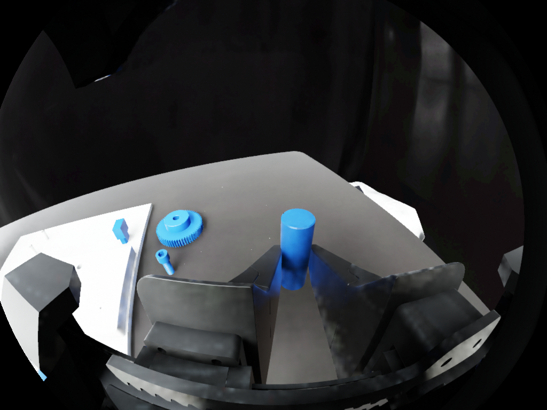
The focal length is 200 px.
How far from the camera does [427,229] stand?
70.0cm

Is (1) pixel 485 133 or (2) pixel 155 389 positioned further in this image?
(1) pixel 485 133

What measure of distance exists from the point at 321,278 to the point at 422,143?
877mm

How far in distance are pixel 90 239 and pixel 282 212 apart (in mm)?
290

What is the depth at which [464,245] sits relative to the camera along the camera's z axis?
1.704 feet

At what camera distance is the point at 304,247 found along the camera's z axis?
93mm

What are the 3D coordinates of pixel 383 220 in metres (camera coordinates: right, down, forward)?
(0.155, 0.022, 0.252)

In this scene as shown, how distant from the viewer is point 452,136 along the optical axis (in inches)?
19.84

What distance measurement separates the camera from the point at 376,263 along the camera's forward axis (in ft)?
0.626

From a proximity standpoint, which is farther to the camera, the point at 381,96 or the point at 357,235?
the point at 381,96

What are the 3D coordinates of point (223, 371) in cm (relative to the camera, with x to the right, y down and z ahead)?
(-1.1, 3.7, 3.2)

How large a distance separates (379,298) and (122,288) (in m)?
0.198

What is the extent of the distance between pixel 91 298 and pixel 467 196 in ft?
3.197

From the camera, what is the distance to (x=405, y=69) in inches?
23.18

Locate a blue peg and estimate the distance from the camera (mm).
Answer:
(300, 225), 88 mm

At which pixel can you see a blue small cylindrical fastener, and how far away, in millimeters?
(165, 258), 164 millimeters

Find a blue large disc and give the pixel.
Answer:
[183,227]

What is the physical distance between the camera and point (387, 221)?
25.0 centimetres

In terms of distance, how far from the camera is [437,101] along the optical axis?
51.4cm
